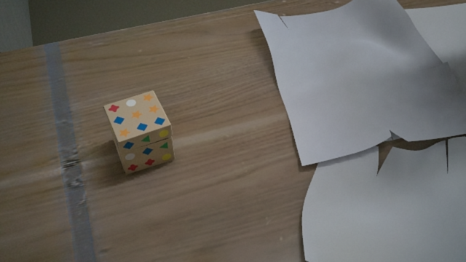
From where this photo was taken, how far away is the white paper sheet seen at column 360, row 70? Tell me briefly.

About 615 mm.

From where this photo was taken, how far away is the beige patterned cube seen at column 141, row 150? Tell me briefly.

About 510 mm.

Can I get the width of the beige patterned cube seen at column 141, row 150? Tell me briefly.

Close to 58 mm.

